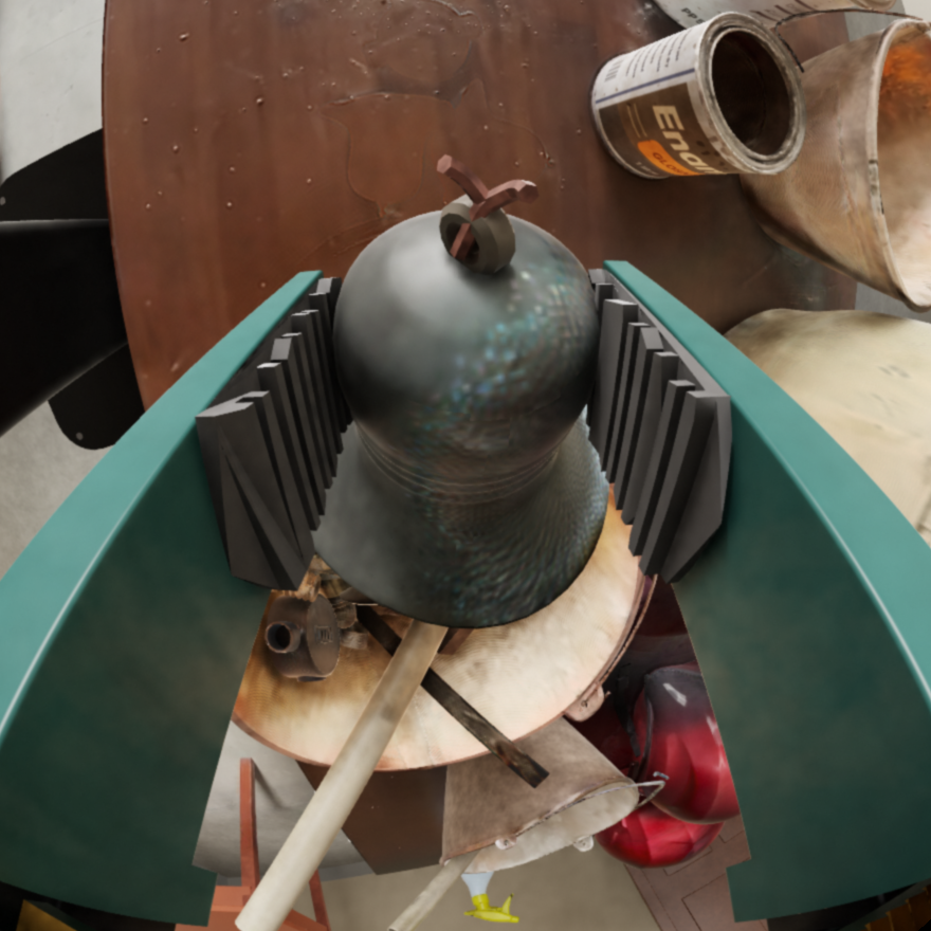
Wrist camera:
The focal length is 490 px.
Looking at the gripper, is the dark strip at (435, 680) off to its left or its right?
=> left
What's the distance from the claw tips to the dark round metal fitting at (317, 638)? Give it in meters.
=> 0.275 meters
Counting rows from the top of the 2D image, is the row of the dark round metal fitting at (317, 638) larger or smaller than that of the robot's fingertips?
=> larger
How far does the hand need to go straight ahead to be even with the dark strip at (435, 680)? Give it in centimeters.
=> 8.8 centimeters
